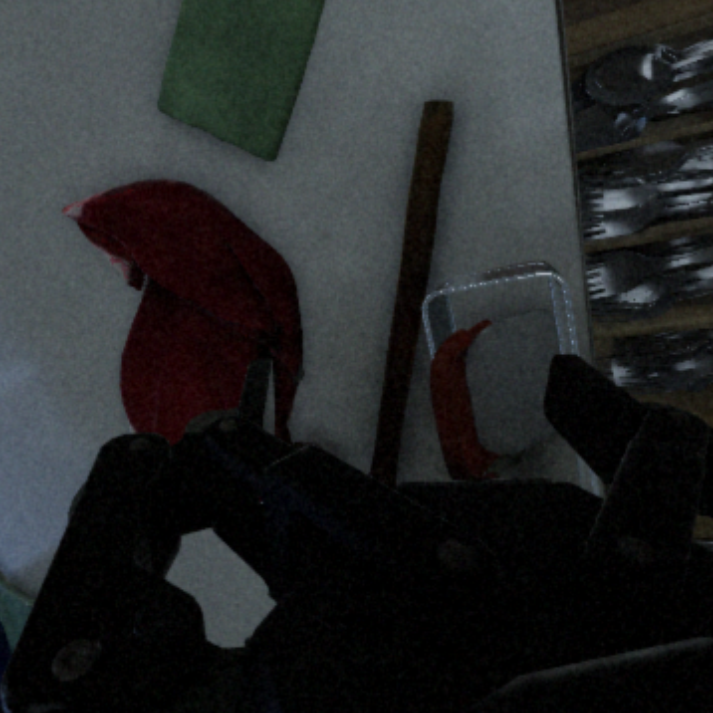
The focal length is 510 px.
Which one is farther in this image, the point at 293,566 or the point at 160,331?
the point at 160,331

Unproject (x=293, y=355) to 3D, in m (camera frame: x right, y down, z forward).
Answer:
(-0.041, -0.001, 0.311)

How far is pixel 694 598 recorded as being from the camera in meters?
0.08

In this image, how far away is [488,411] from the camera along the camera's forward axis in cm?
25.8

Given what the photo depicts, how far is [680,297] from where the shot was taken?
1.362 feet

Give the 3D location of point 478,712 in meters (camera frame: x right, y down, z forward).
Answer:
(0.009, 0.028, 0.042)

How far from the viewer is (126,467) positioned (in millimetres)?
95

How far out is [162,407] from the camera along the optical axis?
0.33 m

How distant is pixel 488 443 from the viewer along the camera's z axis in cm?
26.1

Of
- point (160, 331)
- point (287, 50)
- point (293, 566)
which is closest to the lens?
point (293, 566)

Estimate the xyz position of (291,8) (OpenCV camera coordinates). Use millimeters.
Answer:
(-34, -172, 244)

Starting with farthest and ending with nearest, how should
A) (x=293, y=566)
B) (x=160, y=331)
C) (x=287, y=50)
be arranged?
(x=160, y=331) > (x=287, y=50) > (x=293, y=566)

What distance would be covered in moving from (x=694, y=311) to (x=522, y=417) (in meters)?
0.24

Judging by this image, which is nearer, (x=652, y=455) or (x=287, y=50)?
(x=652, y=455)

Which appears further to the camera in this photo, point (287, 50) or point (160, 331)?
point (160, 331)

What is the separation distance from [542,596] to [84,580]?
6.5 cm

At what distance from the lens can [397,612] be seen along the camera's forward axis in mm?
72

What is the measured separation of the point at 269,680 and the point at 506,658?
3.0cm

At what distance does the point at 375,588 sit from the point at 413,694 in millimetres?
16

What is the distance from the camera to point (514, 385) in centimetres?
26.1

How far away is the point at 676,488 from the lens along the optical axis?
9.0 centimetres

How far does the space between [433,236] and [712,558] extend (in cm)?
20.0

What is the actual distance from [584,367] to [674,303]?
0.32m
